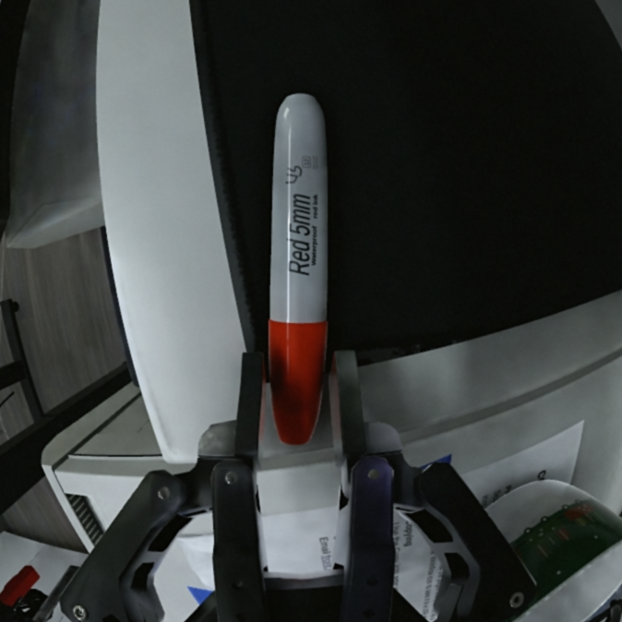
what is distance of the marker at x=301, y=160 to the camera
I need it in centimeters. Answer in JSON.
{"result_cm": 11}
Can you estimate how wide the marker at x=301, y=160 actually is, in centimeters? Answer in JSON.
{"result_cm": 2}
